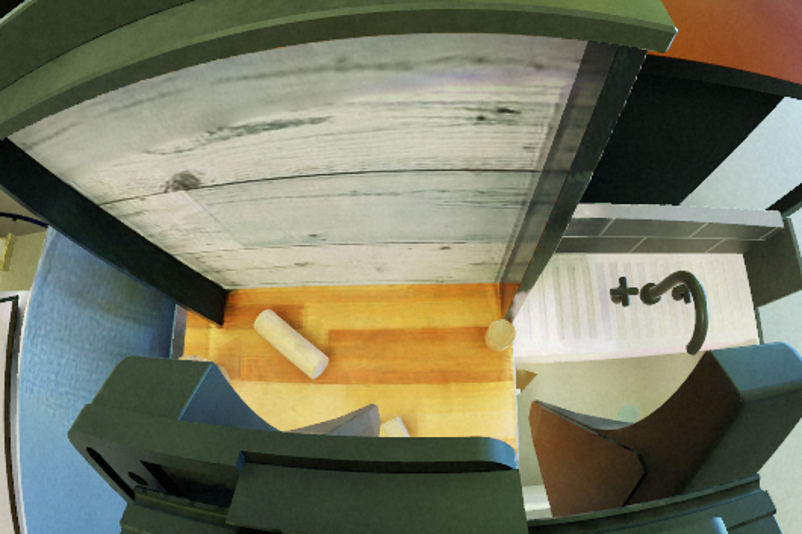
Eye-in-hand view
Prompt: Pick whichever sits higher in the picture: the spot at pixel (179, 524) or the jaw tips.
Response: The jaw tips.

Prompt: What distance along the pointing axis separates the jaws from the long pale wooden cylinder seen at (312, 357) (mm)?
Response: About 191 millimetres.

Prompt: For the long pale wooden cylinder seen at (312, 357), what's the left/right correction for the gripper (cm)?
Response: 14.2 centimetres left.

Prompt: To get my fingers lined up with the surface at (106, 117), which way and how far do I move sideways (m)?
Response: 0.179 metres left.

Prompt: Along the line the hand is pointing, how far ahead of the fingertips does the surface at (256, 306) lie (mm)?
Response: About 256 millimetres.

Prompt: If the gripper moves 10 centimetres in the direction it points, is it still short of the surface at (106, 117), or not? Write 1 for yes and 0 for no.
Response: 0

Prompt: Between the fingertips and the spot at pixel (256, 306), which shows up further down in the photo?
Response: The fingertips.

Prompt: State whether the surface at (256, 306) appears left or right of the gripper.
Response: Left.

